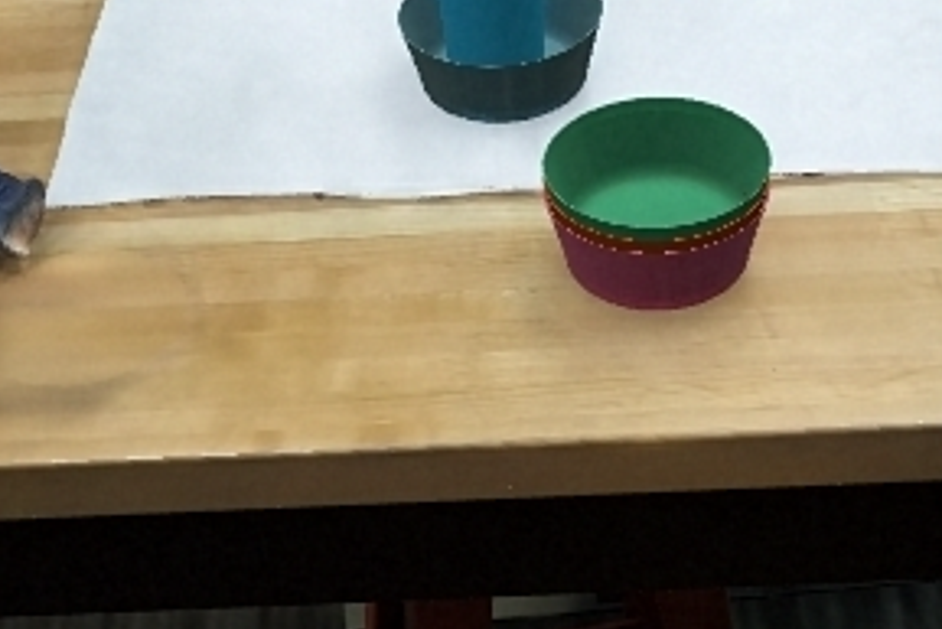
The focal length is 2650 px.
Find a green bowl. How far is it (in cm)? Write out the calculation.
Position in the image: (666, 148)
Edge pixels: (541, 169), (769, 169)
Span in pixels = 769 − 541 = 228 px
Physical span ≈ 12.0 cm
Depth = focal length × physical span ÷ span in pixels = 2650 × 12.0 ÷ 228 = 139.5 cm
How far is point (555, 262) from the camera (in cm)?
143.3
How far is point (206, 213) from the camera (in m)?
1.495
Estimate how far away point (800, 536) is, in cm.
136.3
